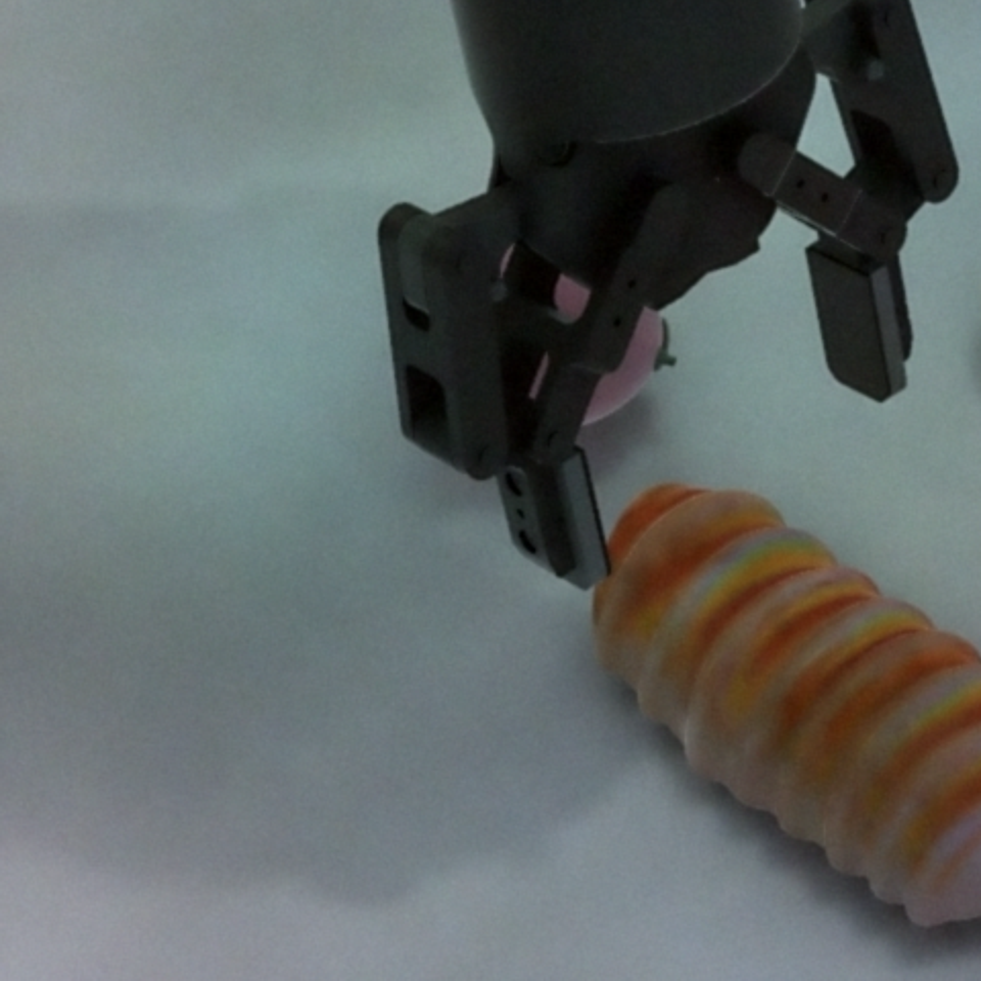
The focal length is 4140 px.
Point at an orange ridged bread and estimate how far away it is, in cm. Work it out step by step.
Position in the image: (941, 822)
Edge pixels: (766, 810), (911, 605)
Size in the image = √((911 − 766)² + (810 − 605)²) = 251 px
Real size ≈ 6.1 cm
Depth = focal length × real size ÷ size in the image = 4140 × 6.1 ÷ 251 = 100.6 cm
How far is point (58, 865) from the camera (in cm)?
97.9
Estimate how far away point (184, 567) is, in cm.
104.8
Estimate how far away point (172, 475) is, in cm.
107.1
